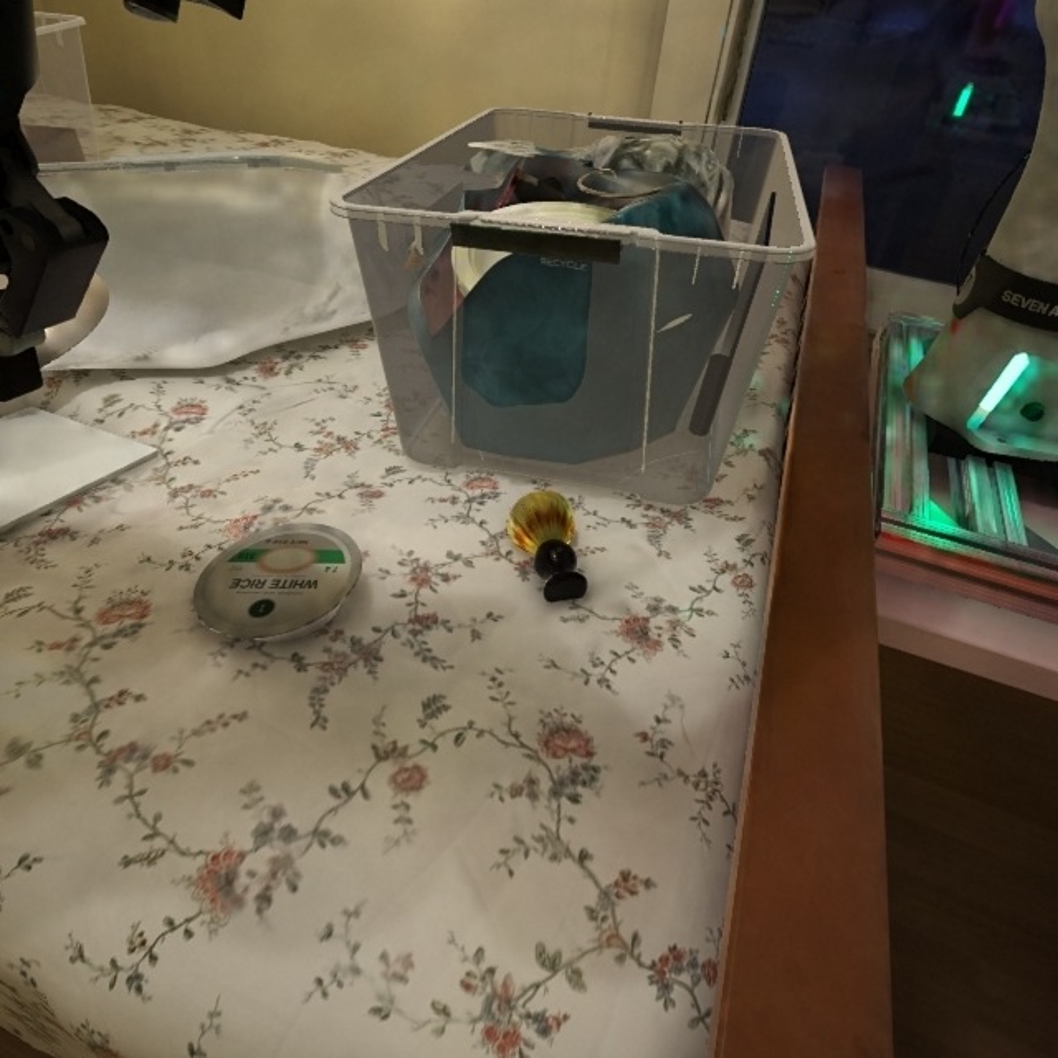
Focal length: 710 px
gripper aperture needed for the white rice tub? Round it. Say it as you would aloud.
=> Twelve centimetres
